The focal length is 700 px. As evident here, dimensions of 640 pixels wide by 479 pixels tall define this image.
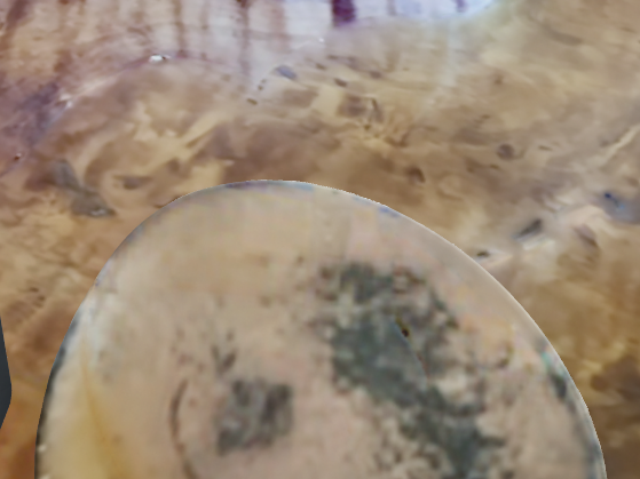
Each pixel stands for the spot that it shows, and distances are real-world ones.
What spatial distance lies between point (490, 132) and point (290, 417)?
6.97 inches

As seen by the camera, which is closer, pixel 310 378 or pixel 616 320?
pixel 310 378

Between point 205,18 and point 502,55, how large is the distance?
11.1cm

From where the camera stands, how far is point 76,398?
94 millimetres

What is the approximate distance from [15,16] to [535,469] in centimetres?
24.7

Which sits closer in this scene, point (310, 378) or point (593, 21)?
point (310, 378)

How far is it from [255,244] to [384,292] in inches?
0.79

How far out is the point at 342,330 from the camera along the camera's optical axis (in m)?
0.10

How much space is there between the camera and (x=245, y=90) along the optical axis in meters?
0.25

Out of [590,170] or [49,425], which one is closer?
[49,425]

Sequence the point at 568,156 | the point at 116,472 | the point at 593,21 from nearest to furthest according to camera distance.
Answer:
the point at 116,472
the point at 568,156
the point at 593,21

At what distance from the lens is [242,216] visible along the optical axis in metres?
0.10

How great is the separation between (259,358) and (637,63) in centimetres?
22.0

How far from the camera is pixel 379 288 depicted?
0.331ft

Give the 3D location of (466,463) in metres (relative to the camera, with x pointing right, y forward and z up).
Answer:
(0.019, 0.093, -0.030)

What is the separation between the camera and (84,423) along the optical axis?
0.09 m

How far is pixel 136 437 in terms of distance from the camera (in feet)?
0.30

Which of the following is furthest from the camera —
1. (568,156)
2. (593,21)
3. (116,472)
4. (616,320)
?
(593,21)

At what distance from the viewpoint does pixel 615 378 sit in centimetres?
21.8

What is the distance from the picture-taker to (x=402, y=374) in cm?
9.7

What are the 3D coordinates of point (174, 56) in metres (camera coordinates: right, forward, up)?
(-0.053, 0.255, 0.067)

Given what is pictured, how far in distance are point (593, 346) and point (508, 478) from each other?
0.468 feet

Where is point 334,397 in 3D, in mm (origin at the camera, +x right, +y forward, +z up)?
(2, 95, -22)
